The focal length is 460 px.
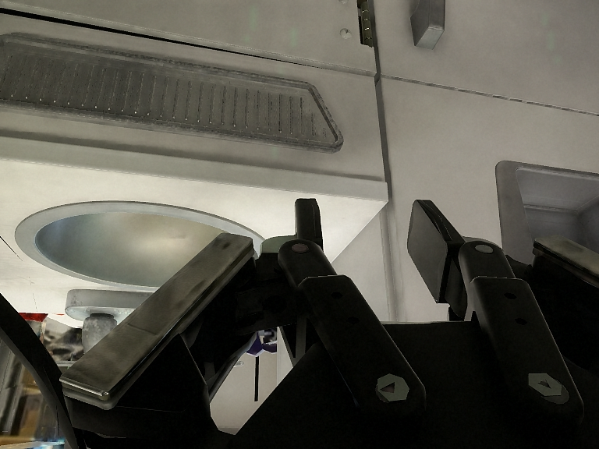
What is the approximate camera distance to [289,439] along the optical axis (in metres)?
0.073

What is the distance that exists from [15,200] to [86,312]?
0.183 m

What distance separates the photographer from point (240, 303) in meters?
0.118

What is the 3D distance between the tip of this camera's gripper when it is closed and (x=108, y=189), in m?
0.131

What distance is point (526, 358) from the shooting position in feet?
0.267

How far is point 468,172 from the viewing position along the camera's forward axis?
0.270 meters

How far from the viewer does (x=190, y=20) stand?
0.263 metres

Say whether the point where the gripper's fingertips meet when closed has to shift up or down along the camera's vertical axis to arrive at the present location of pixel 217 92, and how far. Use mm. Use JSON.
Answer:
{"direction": "up", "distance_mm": 70}

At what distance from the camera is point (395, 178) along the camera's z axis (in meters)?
0.255

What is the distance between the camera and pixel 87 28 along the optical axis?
0.809 ft

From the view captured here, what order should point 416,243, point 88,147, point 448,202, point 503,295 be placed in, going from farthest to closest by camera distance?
point 448,202 → point 88,147 → point 416,243 → point 503,295

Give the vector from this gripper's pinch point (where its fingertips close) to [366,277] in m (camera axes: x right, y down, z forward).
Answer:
(0.015, 0.033, 0.091)

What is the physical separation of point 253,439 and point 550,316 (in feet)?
0.304

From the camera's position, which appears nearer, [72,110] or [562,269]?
[562,269]

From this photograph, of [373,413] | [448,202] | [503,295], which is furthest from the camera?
[448,202]

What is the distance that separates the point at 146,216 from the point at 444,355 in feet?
1.034

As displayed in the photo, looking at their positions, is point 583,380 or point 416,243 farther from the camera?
point 416,243

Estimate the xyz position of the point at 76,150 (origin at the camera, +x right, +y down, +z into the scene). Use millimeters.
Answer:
(-103, -34, 211)

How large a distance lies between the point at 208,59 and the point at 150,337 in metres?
0.210

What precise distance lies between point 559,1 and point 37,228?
1.374 ft

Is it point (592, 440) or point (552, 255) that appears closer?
point (592, 440)

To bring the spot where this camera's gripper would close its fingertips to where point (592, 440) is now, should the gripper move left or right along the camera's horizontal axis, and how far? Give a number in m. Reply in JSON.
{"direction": "right", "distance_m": 0.023}

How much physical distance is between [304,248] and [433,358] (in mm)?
47

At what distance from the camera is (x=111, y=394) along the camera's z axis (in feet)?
0.244

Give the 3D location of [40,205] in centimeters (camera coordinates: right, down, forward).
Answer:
(-13.8, -1.0, 24.2)

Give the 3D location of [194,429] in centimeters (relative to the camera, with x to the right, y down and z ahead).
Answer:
(-1.8, 3.6, 8.0)

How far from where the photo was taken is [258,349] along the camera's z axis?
55.60 inches
